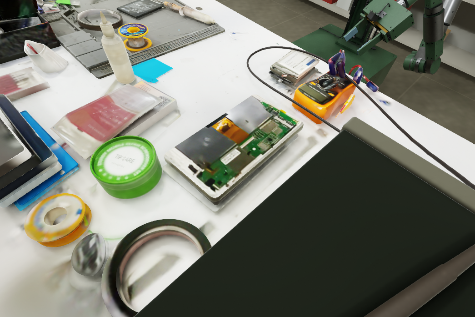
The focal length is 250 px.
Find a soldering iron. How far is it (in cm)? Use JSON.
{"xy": [385, 316], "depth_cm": 10.5}
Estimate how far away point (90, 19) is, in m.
0.55
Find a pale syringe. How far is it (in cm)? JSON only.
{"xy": [194, 12], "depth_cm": 57.9}
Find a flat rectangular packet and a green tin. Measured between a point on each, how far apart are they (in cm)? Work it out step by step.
Flat rectangular packet: at (123, 111), depth ≈ 36.0 cm
Green tin: at (126, 169), depth ≈ 30.0 cm
Difference across the image ≈ 9.0 cm
Depth difference = 36.0 - 30.0 = 6.0 cm
Straight-line distance = sqrt(difference across the image^2 + depth difference^2) = sqrt(9.0^2 + 6.0^2) = 10.8 cm
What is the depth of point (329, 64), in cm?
44.2
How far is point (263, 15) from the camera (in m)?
2.27
